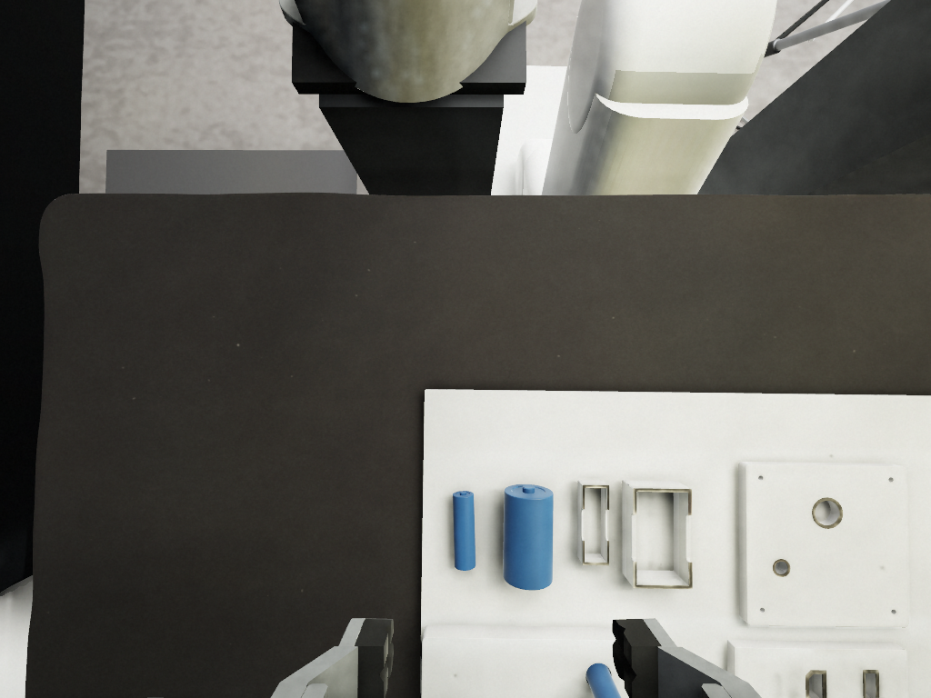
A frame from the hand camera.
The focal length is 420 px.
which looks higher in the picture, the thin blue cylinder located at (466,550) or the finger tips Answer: the thin blue cylinder located at (466,550)
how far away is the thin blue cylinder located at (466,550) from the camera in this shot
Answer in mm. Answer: 284
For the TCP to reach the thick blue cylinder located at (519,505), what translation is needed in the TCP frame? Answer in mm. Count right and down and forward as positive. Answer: [21, -6, 118]
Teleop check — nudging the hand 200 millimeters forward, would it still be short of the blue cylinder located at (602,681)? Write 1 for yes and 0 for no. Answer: 0
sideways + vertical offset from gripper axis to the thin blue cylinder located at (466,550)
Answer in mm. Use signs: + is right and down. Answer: [-12, 29]
